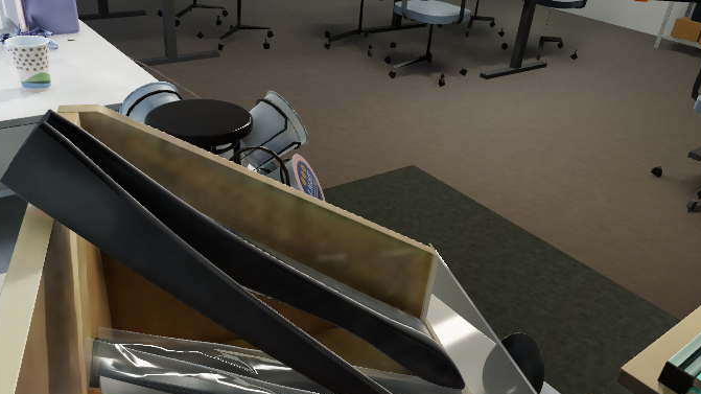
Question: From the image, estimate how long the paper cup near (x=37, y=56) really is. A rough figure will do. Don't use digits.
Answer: thirteen centimetres

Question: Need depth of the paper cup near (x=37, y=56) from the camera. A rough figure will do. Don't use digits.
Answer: one hundred thirty-one centimetres

